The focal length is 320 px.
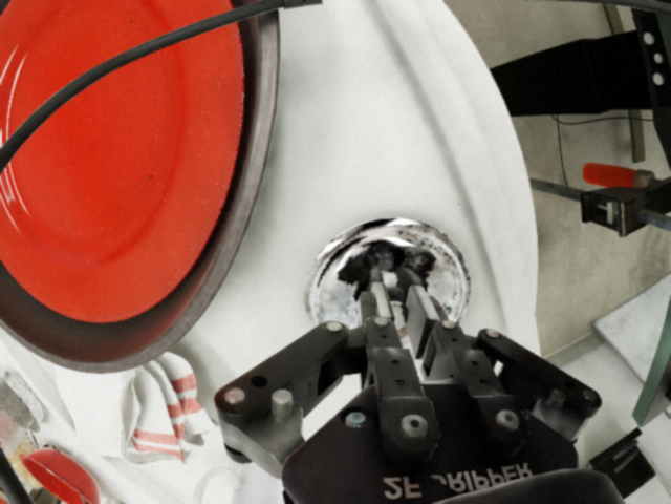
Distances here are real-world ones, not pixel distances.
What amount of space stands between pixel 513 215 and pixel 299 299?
0.143 metres

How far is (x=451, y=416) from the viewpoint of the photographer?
0.078m

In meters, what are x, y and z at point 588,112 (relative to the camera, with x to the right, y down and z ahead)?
(0.262, -0.144, 0.235)

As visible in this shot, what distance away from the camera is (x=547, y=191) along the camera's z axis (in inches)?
8.98

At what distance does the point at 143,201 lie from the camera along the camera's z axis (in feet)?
0.529

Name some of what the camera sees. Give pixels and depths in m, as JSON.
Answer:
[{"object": "red bowl", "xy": [74, 481], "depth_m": 0.258}, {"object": "white towel", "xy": [151, 424], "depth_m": 0.171}]

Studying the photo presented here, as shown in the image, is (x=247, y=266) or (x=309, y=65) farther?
(x=247, y=266)

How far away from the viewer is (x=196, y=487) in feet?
0.654

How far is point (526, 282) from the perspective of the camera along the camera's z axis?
0.160m

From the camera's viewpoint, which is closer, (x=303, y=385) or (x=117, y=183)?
(x=303, y=385)

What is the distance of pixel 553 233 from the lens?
92.1 cm

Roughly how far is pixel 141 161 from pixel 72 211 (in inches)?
2.78

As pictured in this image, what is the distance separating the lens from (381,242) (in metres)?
0.157

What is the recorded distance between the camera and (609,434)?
0.658 m

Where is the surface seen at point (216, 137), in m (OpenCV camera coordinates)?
(-0.055, -0.053, 0.135)

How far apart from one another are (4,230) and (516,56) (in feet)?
3.756

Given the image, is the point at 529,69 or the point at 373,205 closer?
the point at 373,205

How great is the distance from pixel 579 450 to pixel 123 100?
4.234 feet
